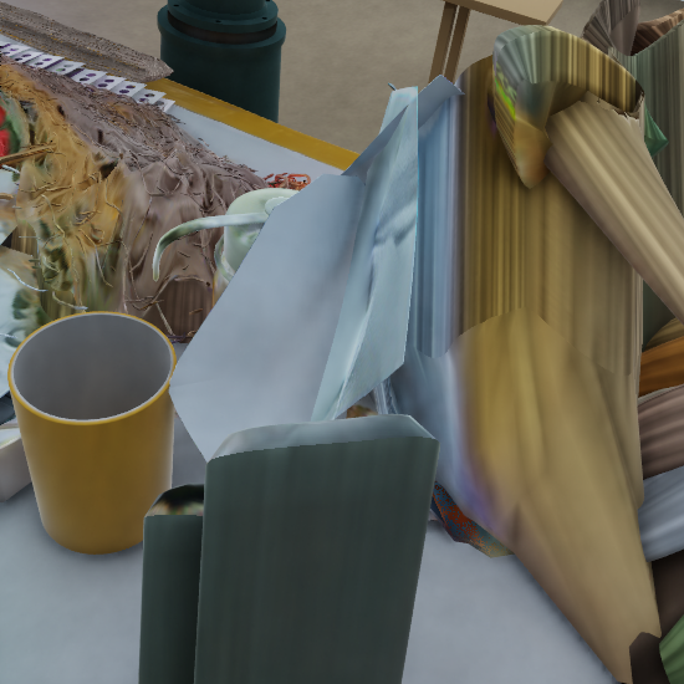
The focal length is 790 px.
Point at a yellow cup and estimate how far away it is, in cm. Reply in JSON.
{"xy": [95, 496], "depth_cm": 42.2}
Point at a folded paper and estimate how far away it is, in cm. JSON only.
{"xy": [376, 311], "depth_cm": 34.9}
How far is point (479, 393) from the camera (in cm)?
47.5
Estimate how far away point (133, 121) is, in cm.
80.1
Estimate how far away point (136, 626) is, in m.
0.434
